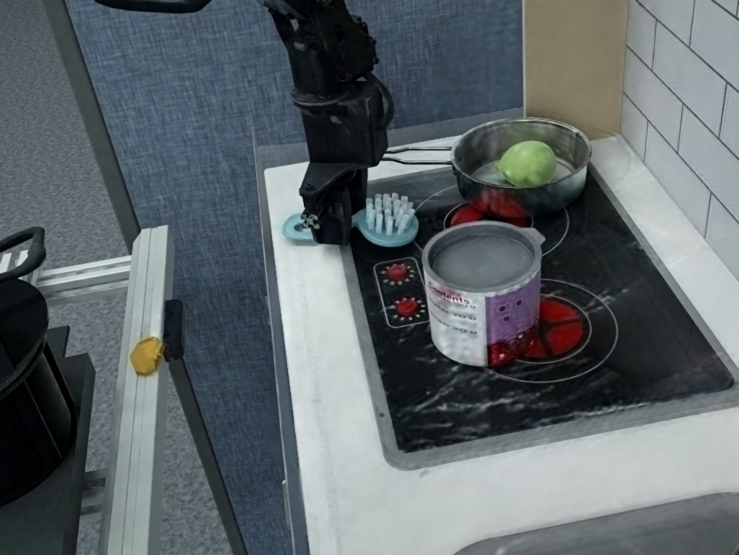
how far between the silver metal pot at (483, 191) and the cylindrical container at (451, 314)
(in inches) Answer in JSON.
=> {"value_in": 6}
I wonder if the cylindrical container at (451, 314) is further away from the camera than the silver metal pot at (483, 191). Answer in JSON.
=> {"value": false}
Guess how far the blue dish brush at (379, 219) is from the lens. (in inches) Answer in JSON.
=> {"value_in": 23}
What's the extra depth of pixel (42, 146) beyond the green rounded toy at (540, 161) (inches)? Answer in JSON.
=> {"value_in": 63}
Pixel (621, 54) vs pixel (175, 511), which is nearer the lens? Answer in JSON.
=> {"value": "pixel (621, 54)"}
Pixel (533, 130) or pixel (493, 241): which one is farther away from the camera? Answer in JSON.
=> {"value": "pixel (533, 130)"}
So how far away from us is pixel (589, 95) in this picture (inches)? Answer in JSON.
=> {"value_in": 26}
